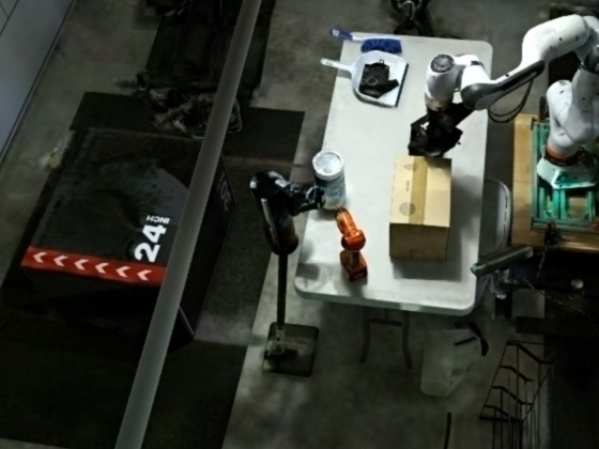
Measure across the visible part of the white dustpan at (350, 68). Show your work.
True size ≈ 33.5 cm
Opposite edges: (321, 60), (403, 83)
Size in pixels = √((403 - 321)² + (83 - 60)²) = 85 px
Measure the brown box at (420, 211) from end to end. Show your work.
True size ≈ 34.6 cm
Opposite edges: (417, 258), (424, 156)
Size in pixels = √((424 - 417)² + (258 - 156)²) = 102 px
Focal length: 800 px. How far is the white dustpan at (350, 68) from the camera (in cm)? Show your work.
Depth = focal length · true size / size in pixels = 800 · 33.5 / 85 = 315.3 cm
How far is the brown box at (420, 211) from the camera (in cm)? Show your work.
Depth = focal length · true size / size in pixels = 800 · 34.6 / 102 = 271.4 cm
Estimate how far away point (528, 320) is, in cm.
343.1
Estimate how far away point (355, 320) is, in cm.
357.5
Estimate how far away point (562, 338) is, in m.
3.447
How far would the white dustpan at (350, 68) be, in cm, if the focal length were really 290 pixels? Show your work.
Depth = focal length · true size / size in pixels = 290 · 33.5 / 85 = 114.3 cm
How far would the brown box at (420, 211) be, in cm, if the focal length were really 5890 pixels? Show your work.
Depth = focal length · true size / size in pixels = 5890 · 34.6 / 102 = 1998.0 cm
